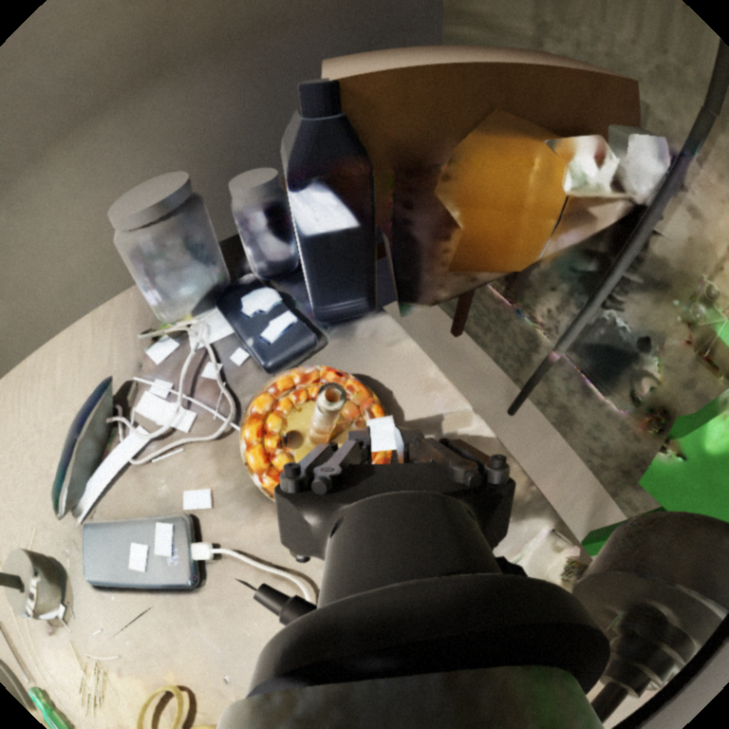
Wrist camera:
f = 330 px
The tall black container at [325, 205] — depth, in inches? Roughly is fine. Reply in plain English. The range from the camera to the tall black container at [325, 205] is 10 in.
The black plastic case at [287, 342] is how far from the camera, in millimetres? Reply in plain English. The camera is separated from the black plastic case at [287, 342] by 344 mm.
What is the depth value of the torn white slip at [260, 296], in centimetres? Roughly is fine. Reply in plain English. In this image, the depth of the torn white slip at [260, 296] is roughly 38 cm.
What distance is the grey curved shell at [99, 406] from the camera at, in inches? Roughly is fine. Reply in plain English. In camera coordinates, the grey curved shell at [99, 406] has a depth of 11 in.
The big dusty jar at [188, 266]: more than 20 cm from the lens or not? Yep
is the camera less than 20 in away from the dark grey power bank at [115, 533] Yep
